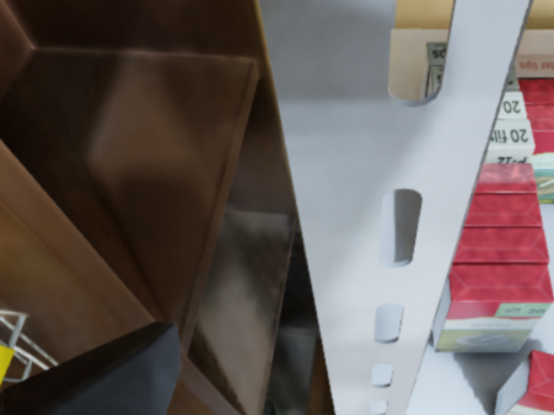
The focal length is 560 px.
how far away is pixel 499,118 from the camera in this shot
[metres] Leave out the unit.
0.338
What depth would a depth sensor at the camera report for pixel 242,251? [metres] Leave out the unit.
0.822
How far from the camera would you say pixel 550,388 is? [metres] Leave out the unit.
0.260
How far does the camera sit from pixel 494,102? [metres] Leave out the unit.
0.075
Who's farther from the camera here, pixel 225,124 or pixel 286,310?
pixel 286,310
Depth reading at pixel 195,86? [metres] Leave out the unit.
0.589
